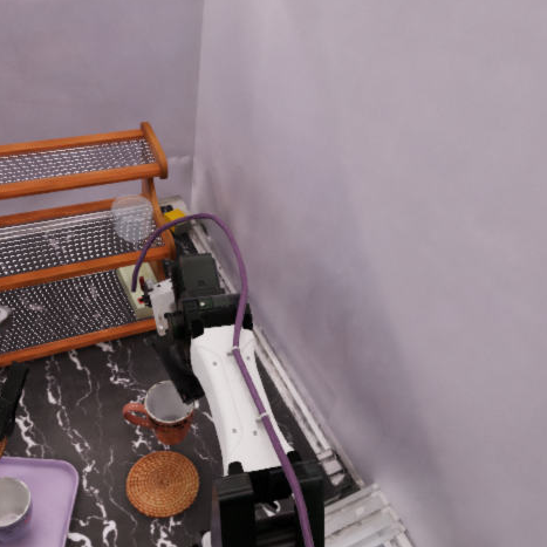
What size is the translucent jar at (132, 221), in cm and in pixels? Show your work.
Real span: about 7.6 cm
Edges: (132, 194), (132, 240)
Apparent span = 240 - 194 = 46 px
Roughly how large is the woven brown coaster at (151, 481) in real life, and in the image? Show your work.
Real span: about 10.9 cm
Edges: (125, 484), (199, 484)
Apparent span = 199 - 125 = 74 px
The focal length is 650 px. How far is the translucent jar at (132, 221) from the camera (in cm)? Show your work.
Depth = focal length * real span / apparent span = 650 * 7.6 / 46 = 107.4 cm
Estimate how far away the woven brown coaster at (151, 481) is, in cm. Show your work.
Depth = focal length * real span / apparent span = 650 * 10.9 / 74 = 95.7 cm
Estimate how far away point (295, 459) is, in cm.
56.4
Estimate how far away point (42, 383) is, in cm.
105.8
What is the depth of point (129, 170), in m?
0.96
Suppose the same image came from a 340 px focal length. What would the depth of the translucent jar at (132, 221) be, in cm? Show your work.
Depth = focal length * real span / apparent span = 340 * 7.6 / 46 = 56.2 cm
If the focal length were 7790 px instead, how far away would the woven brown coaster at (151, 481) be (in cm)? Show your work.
Depth = focal length * real span / apparent span = 7790 * 10.9 / 74 = 1147.4 cm
